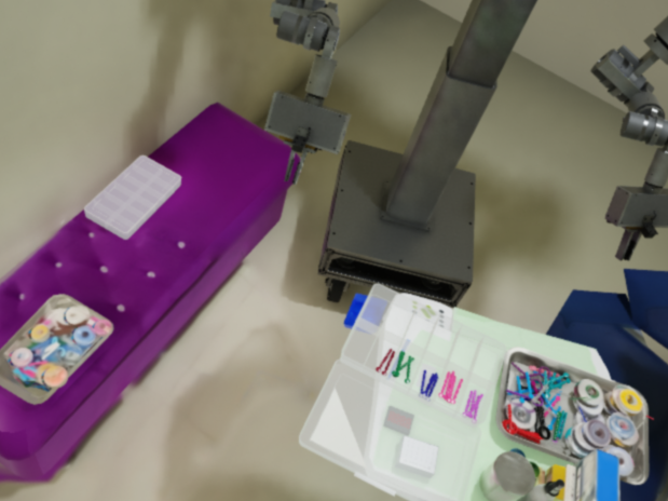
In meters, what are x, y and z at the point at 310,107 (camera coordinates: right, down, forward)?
(-0.049, -0.297, 1.419)

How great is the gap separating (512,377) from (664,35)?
0.94 metres

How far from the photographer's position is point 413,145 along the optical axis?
216.7cm

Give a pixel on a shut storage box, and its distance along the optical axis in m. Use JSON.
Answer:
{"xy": [135, 203], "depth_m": 2.212}

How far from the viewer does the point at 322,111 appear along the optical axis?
141.8 centimetres

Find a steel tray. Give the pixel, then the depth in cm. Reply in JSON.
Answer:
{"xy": [536, 360], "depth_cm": 141.4}

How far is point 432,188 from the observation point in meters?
2.26

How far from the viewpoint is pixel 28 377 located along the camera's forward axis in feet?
5.93

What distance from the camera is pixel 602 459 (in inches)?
47.67

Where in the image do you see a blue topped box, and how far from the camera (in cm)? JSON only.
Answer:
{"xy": [592, 475], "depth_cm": 119.7}

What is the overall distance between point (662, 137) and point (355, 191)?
115.6 cm

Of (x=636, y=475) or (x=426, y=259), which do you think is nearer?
(x=636, y=475)

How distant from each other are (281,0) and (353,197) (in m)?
0.92

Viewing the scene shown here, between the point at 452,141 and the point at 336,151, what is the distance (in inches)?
29.69

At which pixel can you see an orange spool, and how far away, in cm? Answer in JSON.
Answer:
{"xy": [51, 375], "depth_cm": 181.2}

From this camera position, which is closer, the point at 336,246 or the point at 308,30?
the point at 308,30

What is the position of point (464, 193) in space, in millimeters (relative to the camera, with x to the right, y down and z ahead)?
(491, -213, 2566)

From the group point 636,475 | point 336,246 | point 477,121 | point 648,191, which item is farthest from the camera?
point 336,246

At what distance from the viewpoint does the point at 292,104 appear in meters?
1.42

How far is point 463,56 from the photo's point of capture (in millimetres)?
1861

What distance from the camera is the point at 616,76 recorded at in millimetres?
1729
